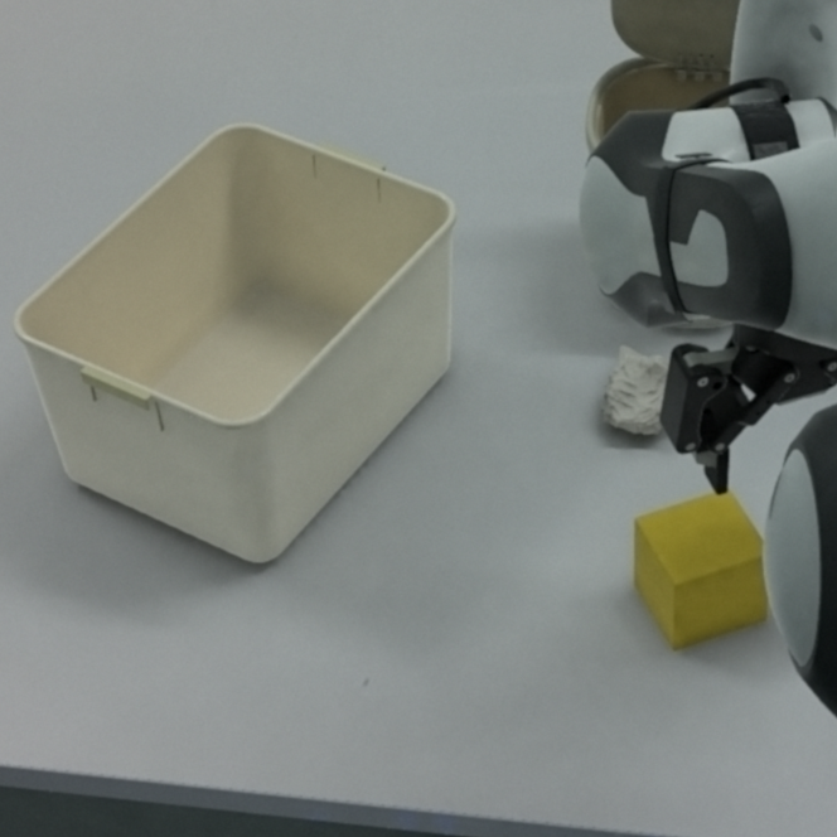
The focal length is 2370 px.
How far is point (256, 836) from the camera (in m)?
2.23
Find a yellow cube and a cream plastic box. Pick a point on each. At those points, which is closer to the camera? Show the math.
Yellow cube: at (704, 540), depth ~ 139.1 cm
Cream plastic box: at (281, 380), depth ~ 157.8 cm
Depths: 139.1 < 157.8
Closer: yellow cube
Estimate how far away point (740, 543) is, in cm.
138.9
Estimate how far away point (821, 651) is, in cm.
71.1
